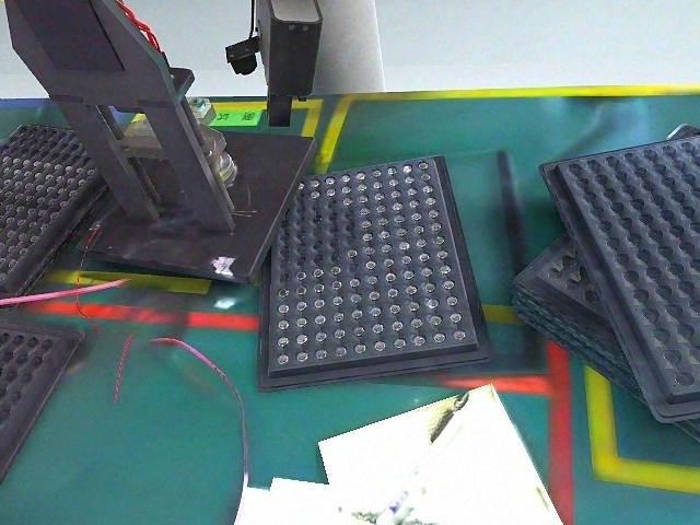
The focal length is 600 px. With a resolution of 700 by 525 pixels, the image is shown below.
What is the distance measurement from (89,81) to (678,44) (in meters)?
2.049

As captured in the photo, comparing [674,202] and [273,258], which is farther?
[273,258]

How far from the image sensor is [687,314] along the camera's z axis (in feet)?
1.527

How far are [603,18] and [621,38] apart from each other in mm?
147

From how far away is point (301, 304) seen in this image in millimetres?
590

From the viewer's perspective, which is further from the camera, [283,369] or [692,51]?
[692,51]

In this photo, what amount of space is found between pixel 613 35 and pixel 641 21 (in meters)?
0.130

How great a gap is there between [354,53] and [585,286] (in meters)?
0.664

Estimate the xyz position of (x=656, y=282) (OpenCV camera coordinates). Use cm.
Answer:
(25.3, 1.7, 49.1)

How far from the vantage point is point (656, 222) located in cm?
52.6

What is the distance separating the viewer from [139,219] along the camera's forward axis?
0.680 meters

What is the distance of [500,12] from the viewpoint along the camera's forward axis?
2.273 m

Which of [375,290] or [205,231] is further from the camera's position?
[205,231]

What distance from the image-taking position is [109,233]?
2.218ft

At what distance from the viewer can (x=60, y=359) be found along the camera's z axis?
0.607 metres

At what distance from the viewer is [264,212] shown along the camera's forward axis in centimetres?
65.8

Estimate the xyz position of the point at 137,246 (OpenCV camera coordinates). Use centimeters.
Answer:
(-23.4, -1.7, 65.6)
